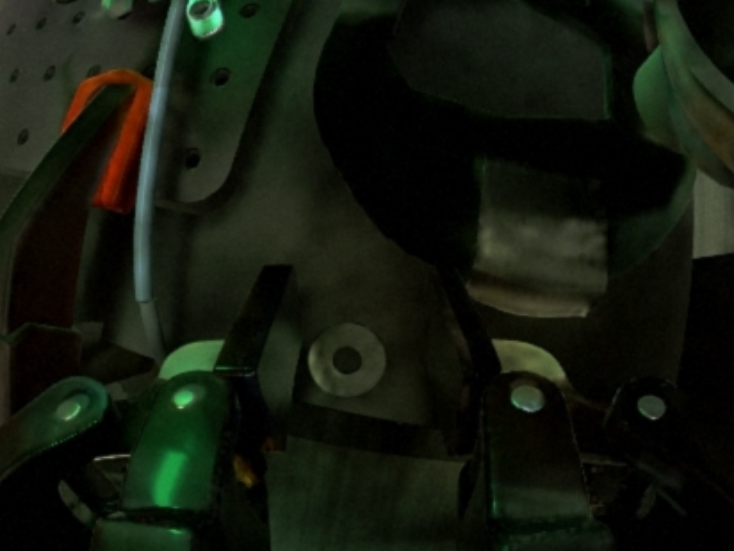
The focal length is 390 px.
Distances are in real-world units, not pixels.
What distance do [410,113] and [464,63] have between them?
1.19 inches

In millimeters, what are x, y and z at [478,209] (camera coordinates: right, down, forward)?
(29, -17, 97)

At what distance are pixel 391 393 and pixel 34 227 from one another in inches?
3.82

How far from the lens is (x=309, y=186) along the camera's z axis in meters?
0.105

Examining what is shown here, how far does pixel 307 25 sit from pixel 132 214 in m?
0.082

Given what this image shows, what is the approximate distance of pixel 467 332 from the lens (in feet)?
0.215

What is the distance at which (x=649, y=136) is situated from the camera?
3.90 inches

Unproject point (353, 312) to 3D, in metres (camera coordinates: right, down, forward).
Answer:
(-0.004, 0.010, 0.103)

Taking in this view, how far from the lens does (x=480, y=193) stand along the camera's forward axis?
98 millimetres

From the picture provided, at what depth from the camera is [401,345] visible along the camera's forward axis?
102 mm

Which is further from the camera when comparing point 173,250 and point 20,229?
point 173,250

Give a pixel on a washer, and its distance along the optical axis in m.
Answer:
[316, 362], 0.099 m

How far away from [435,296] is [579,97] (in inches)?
3.53

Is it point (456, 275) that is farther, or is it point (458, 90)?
point (458, 90)

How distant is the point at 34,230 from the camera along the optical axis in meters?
0.065

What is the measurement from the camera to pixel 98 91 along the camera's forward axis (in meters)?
0.086

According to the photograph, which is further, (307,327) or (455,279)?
(307,327)

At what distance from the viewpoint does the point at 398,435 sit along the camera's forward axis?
36.44 inches
